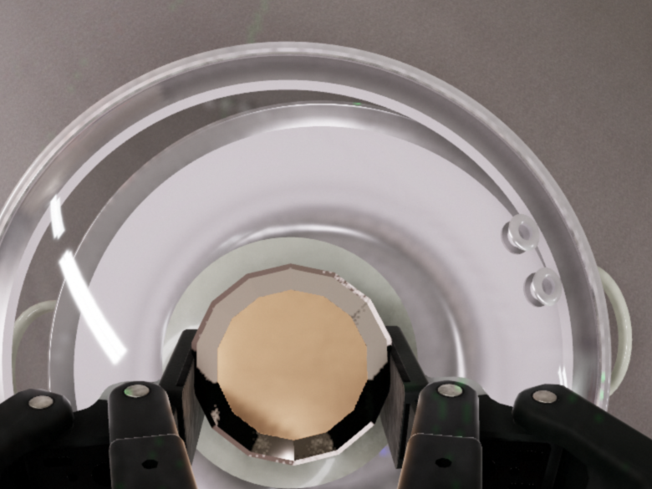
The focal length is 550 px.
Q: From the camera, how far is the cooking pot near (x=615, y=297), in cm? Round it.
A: 25 centimeters
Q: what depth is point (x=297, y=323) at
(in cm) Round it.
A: 13 centimeters
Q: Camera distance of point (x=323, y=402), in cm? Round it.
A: 12 centimeters
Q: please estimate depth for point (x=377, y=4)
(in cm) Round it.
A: 41 centimeters
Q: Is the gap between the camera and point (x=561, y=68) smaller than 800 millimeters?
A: Yes
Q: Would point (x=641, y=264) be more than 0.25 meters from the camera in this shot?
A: Yes
